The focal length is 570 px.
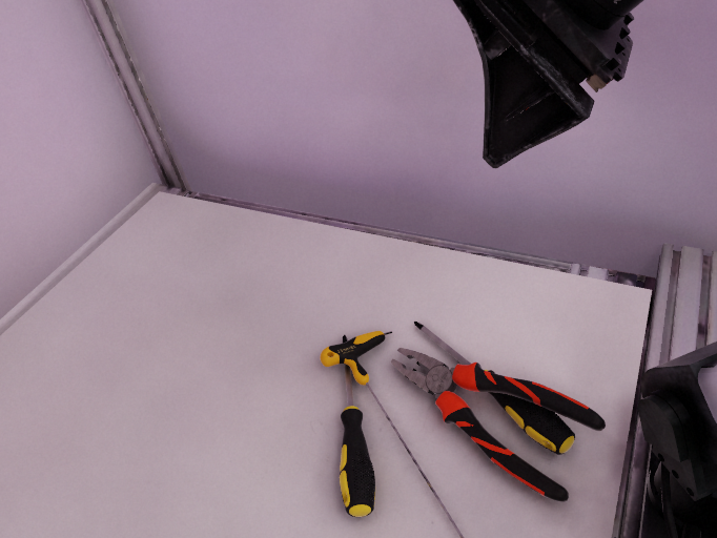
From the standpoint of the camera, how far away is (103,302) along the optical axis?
28.73 inches

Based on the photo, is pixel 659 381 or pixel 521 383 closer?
pixel 659 381

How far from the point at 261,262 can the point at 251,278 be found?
0.031 m

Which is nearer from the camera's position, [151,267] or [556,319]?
[556,319]

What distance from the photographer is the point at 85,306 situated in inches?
28.69

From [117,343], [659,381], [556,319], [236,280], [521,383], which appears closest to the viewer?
[659,381]

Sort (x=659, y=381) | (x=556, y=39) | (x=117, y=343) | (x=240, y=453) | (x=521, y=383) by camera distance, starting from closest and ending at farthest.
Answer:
(x=556, y=39)
(x=659, y=381)
(x=521, y=383)
(x=240, y=453)
(x=117, y=343)

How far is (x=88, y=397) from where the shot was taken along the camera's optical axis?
620mm

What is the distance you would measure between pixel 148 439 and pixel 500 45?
484mm

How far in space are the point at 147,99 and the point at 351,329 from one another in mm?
497

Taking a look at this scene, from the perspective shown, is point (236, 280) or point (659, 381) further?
point (236, 280)

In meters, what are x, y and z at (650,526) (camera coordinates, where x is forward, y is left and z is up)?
(0.424, -0.214, -0.189)

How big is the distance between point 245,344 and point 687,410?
436 millimetres

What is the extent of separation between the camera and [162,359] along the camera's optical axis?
64.4 cm

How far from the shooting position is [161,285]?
73.7cm

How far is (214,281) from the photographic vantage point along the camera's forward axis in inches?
28.68

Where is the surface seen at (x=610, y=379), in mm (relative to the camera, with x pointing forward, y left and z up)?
(546, -238, -105)

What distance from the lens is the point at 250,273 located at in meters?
0.729

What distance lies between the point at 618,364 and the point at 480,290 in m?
0.162

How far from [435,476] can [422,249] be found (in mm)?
297

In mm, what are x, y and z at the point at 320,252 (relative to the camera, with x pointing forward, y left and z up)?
(740, 50, 21)

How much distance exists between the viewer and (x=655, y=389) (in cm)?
38.6

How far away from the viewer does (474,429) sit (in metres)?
0.506
